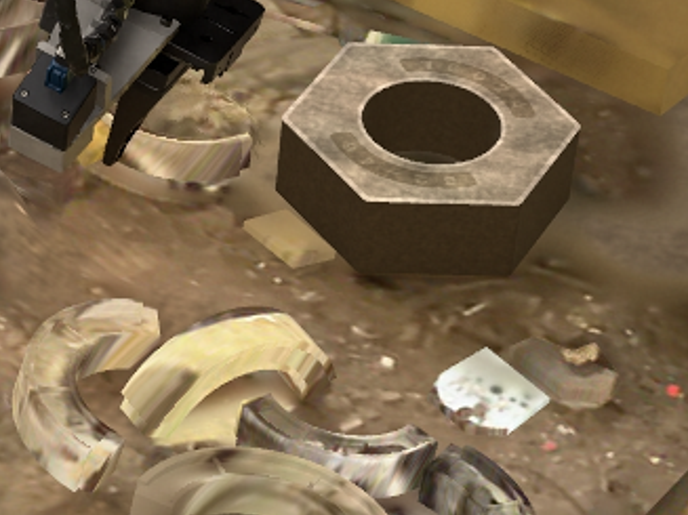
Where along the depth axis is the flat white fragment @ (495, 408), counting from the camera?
6.2 ft
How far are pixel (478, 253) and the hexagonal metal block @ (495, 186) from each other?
0.1 ft
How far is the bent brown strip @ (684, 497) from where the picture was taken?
6.0 ft
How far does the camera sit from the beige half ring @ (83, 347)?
6.0 ft
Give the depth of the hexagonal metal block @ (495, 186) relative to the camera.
6.4 ft
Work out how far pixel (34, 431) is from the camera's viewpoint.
5.9 ft
